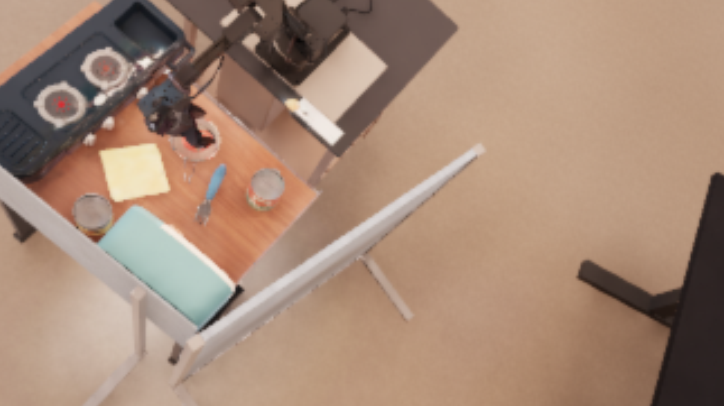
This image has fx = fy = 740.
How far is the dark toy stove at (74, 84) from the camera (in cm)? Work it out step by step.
Actual size ≈ 18.4 cm
Edges: (47, 51), (111, 128)
Apparent size = √((111 - 47)² + (128 - 51)²) = 100 px
Distance = focal length × actual size / apparent size = 740 × 18.4 / 100 = 136.2 cm
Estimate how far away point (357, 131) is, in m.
1.657
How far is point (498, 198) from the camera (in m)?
2.582
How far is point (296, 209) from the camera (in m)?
1.558
